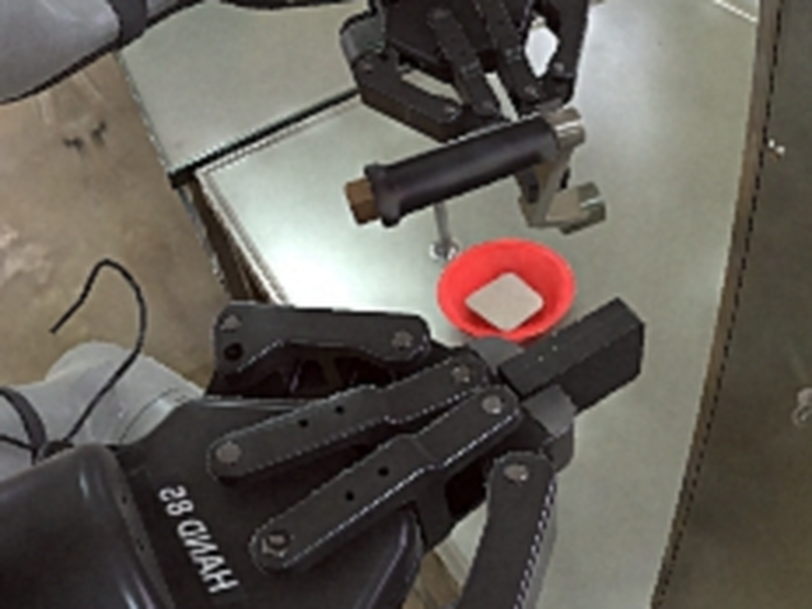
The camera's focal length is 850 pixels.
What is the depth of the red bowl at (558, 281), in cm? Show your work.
Physical span ~ 17.3 cm
Edge pixels: (438, 290), (573, 290)
Span in pixels = 573 - 438 = 135 px
Distance from the camera = focal length * physical span / span in pixels = 850 * 17.3 / 135 = 108.9 cm
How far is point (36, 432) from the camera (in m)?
0.444
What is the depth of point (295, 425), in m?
0.182
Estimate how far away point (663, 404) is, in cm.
96.4
